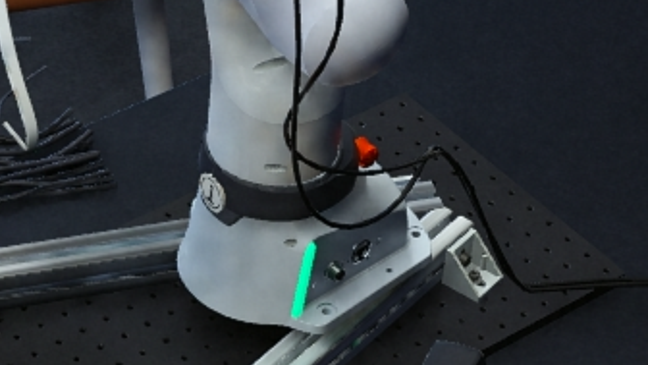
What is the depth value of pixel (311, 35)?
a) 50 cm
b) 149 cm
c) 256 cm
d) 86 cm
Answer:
c) 256 cm
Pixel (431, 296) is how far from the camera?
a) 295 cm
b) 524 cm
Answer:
a) 295 cm
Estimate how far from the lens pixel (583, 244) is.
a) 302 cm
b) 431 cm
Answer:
a) 302 cm
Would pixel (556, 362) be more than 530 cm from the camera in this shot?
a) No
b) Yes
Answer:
a) No
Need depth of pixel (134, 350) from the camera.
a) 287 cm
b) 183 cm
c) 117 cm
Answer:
a) 287 cm
